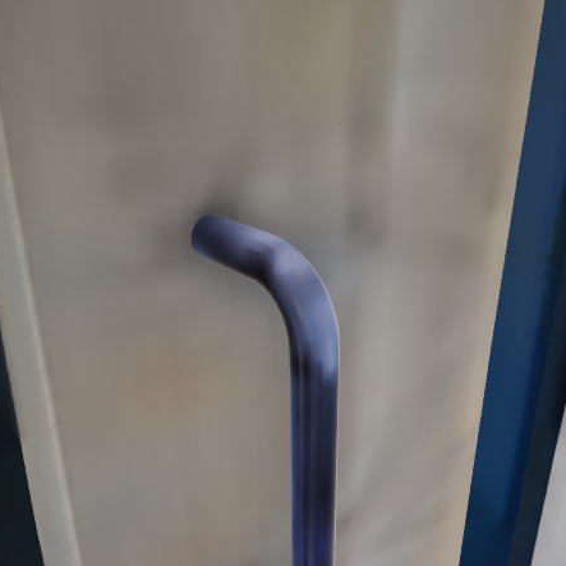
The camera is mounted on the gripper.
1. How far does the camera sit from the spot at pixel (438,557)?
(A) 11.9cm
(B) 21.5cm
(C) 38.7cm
(B) 21.5cm
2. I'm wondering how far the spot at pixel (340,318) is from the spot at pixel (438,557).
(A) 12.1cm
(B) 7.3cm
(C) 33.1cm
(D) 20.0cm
(A) 12.1cm
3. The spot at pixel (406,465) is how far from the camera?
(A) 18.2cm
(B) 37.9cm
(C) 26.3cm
(A) 18.2cm
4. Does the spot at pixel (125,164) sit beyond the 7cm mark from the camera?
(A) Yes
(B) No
(A) Yes
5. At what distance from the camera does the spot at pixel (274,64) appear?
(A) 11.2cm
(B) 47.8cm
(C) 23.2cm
(A) 11.2cm
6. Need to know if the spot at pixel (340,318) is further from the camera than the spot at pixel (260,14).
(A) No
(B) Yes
(B) Yes
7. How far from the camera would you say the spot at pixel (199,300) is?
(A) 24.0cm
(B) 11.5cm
(B) 11.5cm
